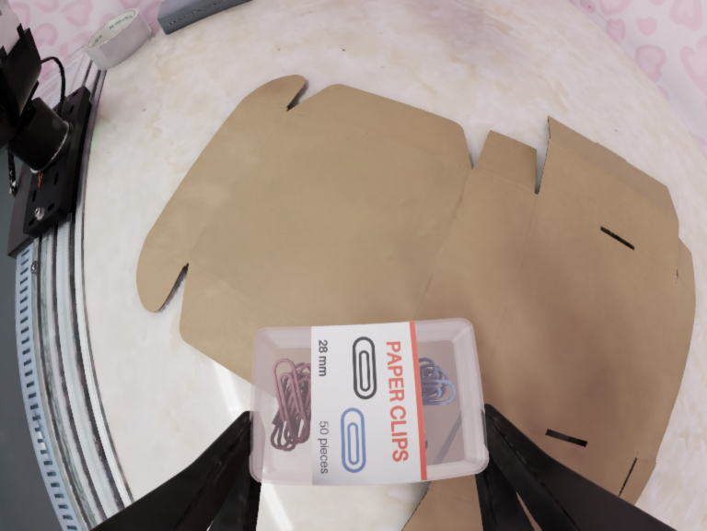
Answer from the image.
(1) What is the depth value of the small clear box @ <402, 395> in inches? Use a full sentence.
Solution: Relative to the camera, the small clear box @ <402, 395> sits at a depth of 3.4 inches.
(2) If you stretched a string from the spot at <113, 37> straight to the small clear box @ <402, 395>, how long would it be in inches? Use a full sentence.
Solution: Measured in 3D, the distance from the spot at <113, 37> to the small clear box @ <402, 395> is 19.4 inches.
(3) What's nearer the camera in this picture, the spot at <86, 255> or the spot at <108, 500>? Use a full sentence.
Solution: Between the spot at <108, 500> and the spot at <86, 255>, the nearer to the camera turns out to be the spot at <108, 500>.
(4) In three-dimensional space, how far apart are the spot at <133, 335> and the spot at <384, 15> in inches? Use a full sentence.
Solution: A string stretched from the spot at <133, 335> to the spot at <384, 15> would measure 15.5 inches.
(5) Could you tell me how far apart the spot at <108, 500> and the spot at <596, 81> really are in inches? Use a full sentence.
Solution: Taking depth into account, the spot at <108, 500> and the spot at <596, 81> are 24.4 inches apart.
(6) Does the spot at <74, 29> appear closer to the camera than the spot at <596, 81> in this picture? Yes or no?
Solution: no
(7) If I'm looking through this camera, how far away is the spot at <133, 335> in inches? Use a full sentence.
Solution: The spot at <133, 335> has a depth from the camera of 7.7 inches.
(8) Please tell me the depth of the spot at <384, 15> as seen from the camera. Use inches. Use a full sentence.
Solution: The spot at <384, 15> lies at roughly 11.2 inches from the camera.
